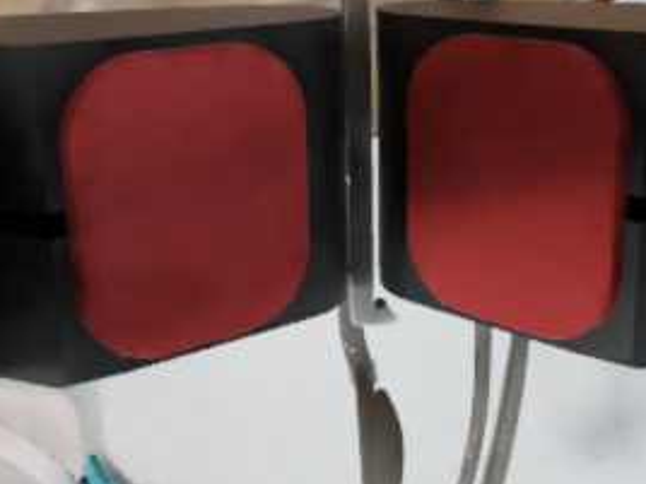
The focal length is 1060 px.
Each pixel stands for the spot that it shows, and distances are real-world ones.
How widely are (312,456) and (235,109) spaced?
27.8 centimetres

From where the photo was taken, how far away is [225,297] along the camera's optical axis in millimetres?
124

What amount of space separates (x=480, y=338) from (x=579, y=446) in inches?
3.50

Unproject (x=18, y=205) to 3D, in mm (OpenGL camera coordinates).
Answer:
(-32, 4, -113)

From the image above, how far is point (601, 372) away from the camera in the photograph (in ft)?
0.85

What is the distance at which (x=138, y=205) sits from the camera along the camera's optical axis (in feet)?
0.38

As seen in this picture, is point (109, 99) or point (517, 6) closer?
point (109, 99)

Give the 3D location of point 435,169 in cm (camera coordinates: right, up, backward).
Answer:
(1.4, 0.9, -12.9)

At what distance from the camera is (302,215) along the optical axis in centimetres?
12.8

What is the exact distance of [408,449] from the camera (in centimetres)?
32.9

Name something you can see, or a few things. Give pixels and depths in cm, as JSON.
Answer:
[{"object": "thin frame glasses", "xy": [389, 456], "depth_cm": 16.8}]

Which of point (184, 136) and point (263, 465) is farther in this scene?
point (263, 465)

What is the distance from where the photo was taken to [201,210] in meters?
0.12

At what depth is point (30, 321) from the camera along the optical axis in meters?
0.12

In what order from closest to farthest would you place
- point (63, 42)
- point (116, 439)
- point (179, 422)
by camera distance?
point (63, 42) < point (179, 422) < point (116, 439)

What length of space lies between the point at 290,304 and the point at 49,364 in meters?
0.03

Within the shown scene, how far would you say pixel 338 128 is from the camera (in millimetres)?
134

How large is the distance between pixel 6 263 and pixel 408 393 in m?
0.23
